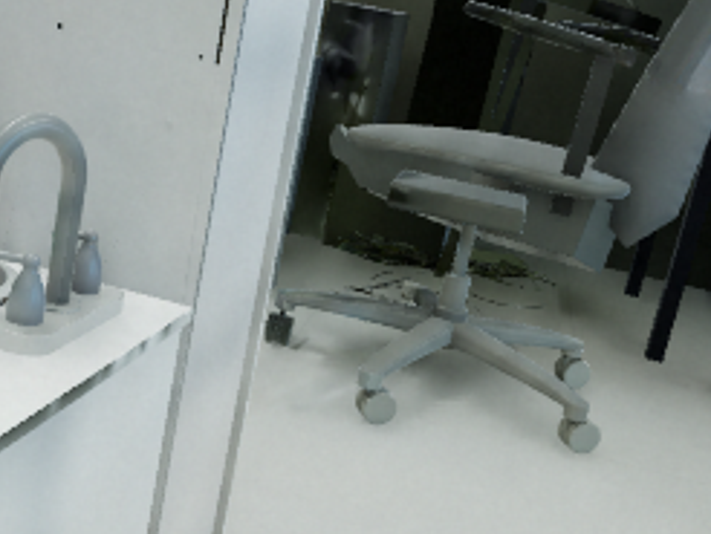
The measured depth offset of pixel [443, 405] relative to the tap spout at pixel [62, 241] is one hundred thirty-seven centimetres.
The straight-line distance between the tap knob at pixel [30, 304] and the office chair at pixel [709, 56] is one hundred eighty-three centimetres.
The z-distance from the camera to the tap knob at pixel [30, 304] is eighty centimetres.
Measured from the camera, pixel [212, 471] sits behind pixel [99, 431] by thirty-eight centimetres.
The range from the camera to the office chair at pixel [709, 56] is two hundred thirty-one centimetres.
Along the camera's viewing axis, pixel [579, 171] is two hundred thirty-three centimetres out.
